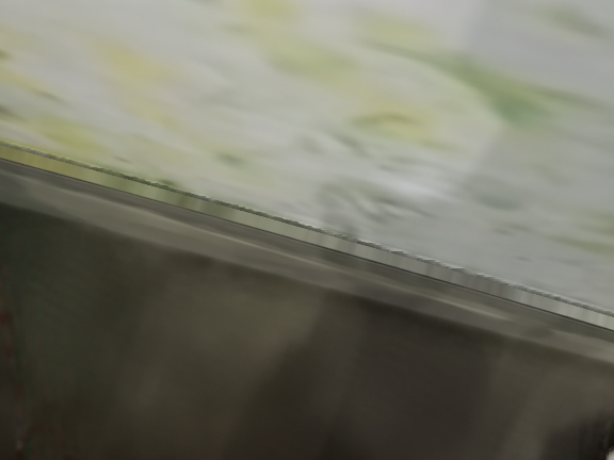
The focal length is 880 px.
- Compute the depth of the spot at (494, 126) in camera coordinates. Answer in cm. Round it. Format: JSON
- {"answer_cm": 12}
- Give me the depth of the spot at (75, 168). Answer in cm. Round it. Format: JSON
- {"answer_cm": 20}
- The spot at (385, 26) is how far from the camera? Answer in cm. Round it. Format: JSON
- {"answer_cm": 10}
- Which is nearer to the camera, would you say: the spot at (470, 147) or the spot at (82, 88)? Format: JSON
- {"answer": "spot at (470, 147)"}
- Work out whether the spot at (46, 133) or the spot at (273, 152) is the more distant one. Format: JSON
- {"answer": "spot at (46, 133)"}
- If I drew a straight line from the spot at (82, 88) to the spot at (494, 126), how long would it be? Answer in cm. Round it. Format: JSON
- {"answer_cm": 7}
